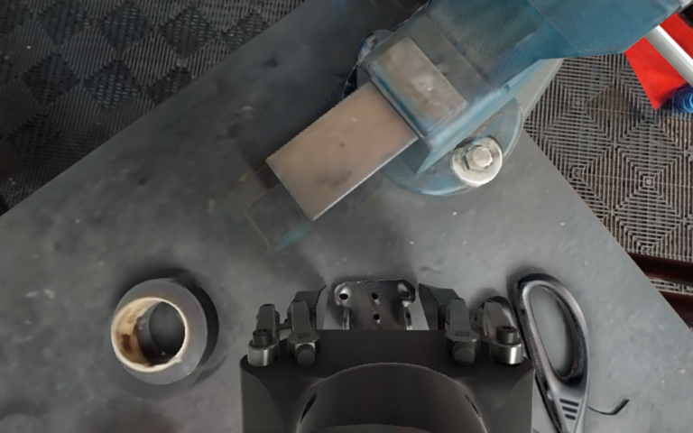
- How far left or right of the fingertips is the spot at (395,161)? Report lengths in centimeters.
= 1.4 to the right
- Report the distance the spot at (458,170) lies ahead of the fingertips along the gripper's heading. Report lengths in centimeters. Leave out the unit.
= 0.7
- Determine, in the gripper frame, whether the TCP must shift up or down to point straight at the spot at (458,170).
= up
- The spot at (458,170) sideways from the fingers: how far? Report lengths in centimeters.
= 5.2 to the right
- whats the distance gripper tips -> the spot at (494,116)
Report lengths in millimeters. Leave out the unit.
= 131
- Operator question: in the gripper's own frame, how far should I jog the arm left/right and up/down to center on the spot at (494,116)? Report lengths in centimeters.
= 7.5 to the right, 10.7 up
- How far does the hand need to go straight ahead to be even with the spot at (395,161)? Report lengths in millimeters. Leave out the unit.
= 9
